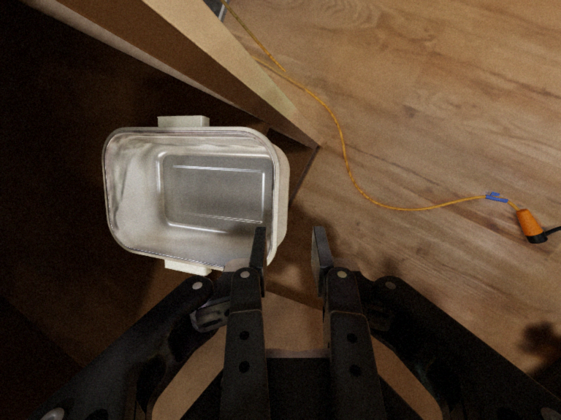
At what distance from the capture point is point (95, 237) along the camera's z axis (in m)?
0.340

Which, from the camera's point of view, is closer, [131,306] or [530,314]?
[131,306]

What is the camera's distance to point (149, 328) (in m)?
0.075

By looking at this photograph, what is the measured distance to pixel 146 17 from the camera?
3.57 inches

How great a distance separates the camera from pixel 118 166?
0.787 feet

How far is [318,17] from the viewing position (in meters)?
0.587

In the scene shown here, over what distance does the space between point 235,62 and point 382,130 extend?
0.536 m

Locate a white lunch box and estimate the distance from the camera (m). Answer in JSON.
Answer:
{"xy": [192, 190], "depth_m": 0.269}

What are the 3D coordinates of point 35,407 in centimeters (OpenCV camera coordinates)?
(-36.8, 29.8, 34.0)

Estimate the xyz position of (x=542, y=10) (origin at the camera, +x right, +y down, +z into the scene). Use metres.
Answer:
(0.536, -0.409, 0.462)

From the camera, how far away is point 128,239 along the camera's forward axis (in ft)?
0.809

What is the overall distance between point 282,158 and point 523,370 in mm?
848

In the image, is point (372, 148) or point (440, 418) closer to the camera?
point (440, 418)

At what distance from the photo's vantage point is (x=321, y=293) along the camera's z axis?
0.112 m

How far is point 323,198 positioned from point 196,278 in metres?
0.588

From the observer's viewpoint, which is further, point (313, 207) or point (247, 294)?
point (313, 207)

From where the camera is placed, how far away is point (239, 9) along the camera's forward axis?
0.645 m
